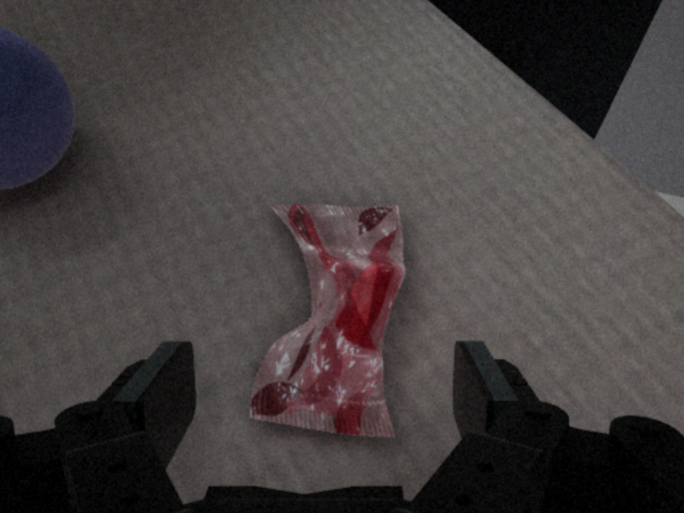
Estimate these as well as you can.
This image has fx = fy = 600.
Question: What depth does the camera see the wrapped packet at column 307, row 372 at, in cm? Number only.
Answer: 19.8

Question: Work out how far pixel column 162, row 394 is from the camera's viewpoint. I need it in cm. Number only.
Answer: 13.5

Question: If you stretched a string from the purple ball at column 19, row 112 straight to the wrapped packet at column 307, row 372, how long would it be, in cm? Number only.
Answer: 14.0

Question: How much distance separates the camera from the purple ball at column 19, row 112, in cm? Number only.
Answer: 21.7

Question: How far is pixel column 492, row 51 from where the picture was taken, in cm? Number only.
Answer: 39.3

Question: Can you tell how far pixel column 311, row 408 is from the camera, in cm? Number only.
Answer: 19.7

